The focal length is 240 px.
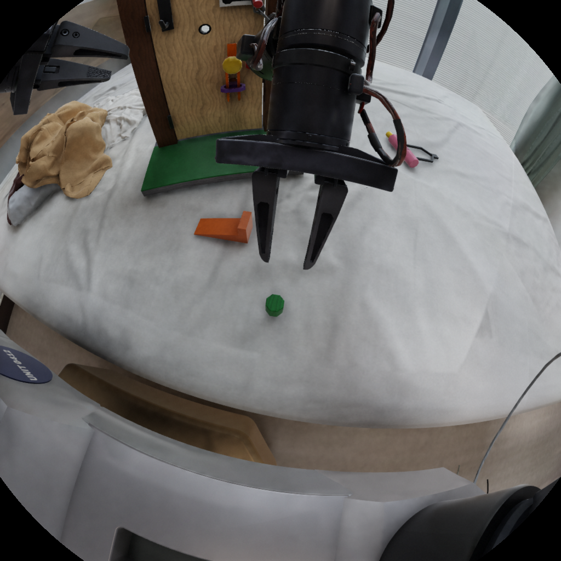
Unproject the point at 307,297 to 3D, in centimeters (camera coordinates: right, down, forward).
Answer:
(3.0, 1.9, 26.1)

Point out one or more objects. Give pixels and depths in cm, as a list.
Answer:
- tan cloth (78, 142): 28.6 cm
- pale grey cloth (29, 198): 27.2 cm
- pink cylinder (408, 157): 35.8 cm
- plug (273, 303): 21.8 cm
- wedge (227, 225): 27.7 cm

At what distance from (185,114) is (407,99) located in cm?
69.7

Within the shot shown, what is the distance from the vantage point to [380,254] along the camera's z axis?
28.2 centimetres

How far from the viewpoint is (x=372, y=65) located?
0.094m

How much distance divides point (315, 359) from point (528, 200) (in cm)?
85.2

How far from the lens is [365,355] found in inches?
9.36

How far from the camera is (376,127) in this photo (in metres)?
0.421

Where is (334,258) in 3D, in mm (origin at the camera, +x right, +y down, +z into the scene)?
(65, -26, 278)

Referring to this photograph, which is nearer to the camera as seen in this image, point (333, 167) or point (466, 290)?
point (333, 167)

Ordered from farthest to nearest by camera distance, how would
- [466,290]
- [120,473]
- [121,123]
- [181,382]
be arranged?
[121,123] > [466,290] > [181,382] > [120,473]

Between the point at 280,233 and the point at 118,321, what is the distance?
230mm

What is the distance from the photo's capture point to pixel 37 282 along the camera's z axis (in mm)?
243

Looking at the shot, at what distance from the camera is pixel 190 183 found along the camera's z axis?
0.309 metres

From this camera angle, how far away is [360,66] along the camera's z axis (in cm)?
9.9

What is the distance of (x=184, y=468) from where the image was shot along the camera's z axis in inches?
3.83

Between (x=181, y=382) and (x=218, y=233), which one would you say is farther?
(x=218, y=233)

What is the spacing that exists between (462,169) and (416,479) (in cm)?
60.0
